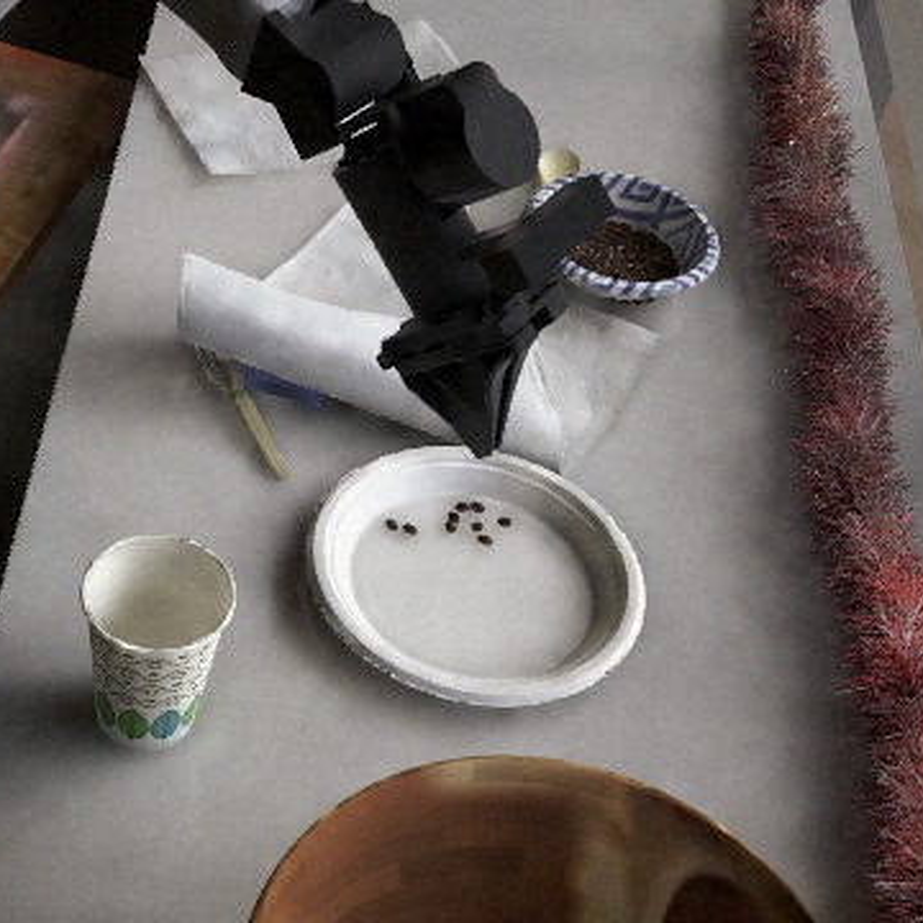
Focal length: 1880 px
Between the white patterned paper cup @ (147, 619) and the utensil @ (226, 380), the one closer to the camera is the white patterned paper cup.
The white plate @ (534, 621) appears at a camera distance of 1.2 meters.
A straight line from the utensil @ (226, 380) to the white plate @ (534, 621) would be 0.3 meters long.
